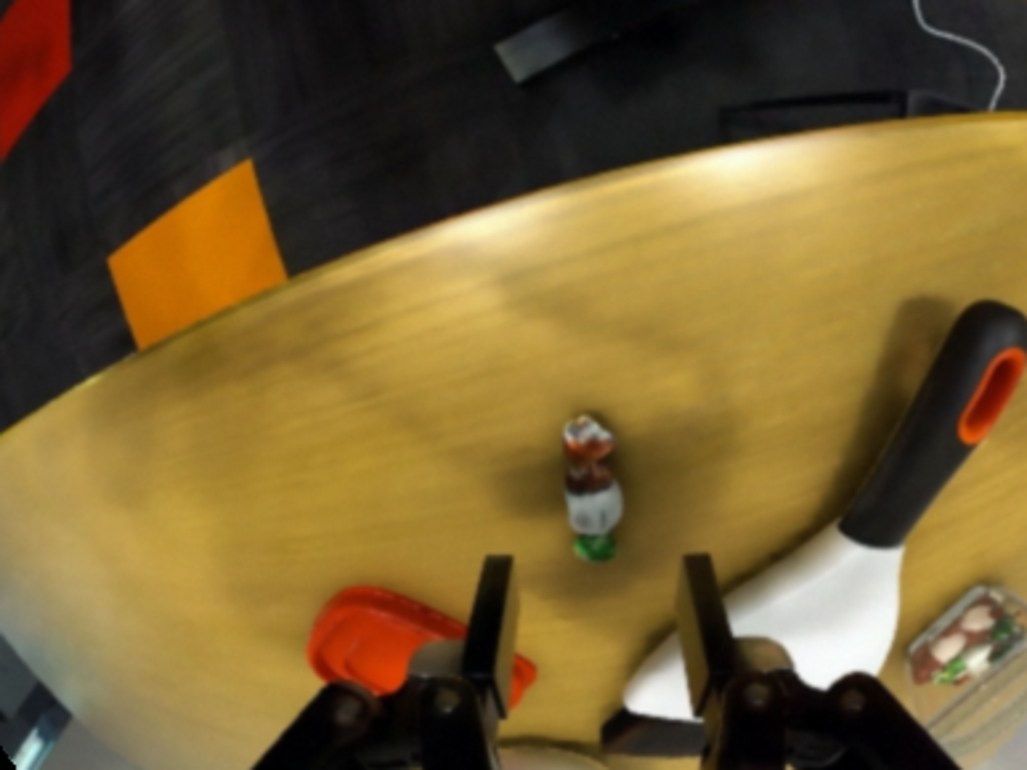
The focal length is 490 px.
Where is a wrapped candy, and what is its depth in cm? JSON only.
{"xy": [593, 511], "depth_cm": 15.8}
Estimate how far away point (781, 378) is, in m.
0.16
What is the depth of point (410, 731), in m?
0.07
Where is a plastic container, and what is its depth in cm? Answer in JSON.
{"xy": [977, 659], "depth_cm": 15.9}
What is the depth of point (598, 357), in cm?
15.7
